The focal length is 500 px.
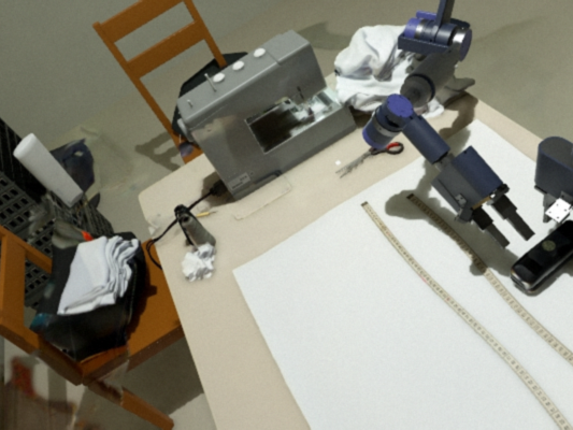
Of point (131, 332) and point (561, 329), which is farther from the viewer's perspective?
point (131, 332)

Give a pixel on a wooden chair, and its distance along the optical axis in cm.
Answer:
[149,58], 218.6 cm

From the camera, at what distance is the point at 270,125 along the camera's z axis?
1.348 meters

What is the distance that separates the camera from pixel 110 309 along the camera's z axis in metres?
1.568

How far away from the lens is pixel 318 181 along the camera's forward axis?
1.273 meters

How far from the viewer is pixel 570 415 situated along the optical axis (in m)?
0.750

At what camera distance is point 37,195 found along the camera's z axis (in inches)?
81.97

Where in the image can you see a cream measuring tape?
(495, 282)

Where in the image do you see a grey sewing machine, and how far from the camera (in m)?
(263, 83), 1.168 m

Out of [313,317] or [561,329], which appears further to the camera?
[313,317]

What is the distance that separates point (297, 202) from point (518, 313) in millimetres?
577

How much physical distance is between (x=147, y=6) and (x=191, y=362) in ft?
4.851

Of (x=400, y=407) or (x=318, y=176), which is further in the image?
(x=318, y=176)

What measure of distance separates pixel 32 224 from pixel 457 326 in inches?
69.89

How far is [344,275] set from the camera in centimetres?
106.1

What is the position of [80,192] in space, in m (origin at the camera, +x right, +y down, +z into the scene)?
(-0.921, -0.098, 2.251)

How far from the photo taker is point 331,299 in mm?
1036

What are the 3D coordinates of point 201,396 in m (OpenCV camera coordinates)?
(-0.331, 0.707, 1.957)

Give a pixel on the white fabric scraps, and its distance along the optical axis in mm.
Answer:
(195,259), 1222 mm

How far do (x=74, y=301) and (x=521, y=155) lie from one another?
125.8 cm

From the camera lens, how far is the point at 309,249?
1.141m
